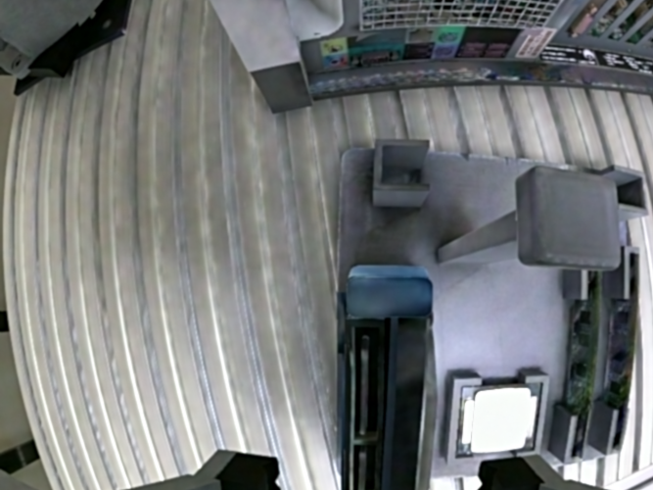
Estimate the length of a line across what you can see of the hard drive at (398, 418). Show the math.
Actual span ≈ 2.1 cm
Endpoints: (341, 417), (435, 420)
Span in pixels = √((435 − 341)² + (420 − 417)²) = 94 px
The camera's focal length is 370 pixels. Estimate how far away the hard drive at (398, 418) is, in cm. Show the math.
Distance = focal length × actual span / span in pixels = 370 × 2.1 / 94 = 8.3 cm
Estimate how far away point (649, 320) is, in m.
0.236
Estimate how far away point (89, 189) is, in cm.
22.9
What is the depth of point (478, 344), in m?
0.226
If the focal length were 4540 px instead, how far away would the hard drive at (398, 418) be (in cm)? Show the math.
Distance = focal length × actual span / span in pixels = 4540 × 2.1 / 94 = 101.4 cm
